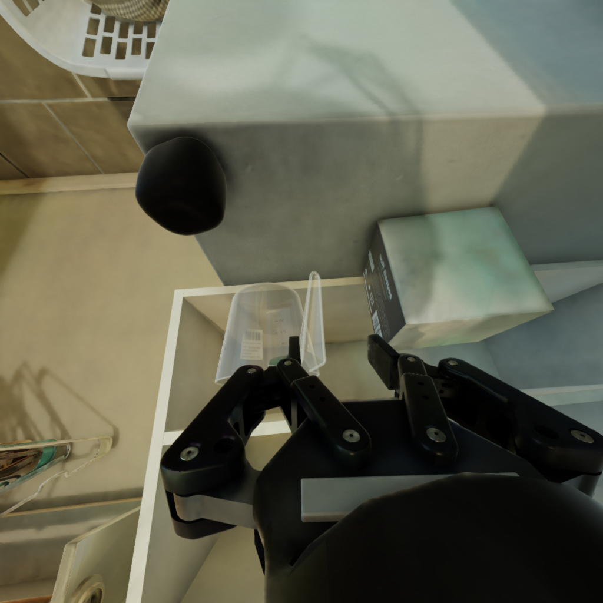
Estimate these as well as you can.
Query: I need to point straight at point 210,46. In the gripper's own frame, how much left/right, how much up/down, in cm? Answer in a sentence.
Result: Aligning the claw with point 210,46 in gripper coordinates takes 9.2 cm left and 22.9 cm up.
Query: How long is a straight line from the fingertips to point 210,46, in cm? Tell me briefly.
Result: Straight-line range from the fingertips to point 210,46: 25.7 cm.
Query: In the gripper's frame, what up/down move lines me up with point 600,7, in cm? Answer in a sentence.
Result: In the gripper's own frame, the vertical correction needed to align with point 600,7 is 30.3 cm up.
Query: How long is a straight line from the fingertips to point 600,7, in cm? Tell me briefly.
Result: Straight-line range from the fingertips to point 600,7: 43.0 cm.
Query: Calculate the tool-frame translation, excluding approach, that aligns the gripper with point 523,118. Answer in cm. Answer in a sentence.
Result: The in-plane displacement from the gripper axis to point 523,118 amounts to 13.2 cm right and 15.9 cm up.
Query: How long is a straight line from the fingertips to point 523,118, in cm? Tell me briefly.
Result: Straight-line range from the fingertips to point 523,118: 20.8 cm.
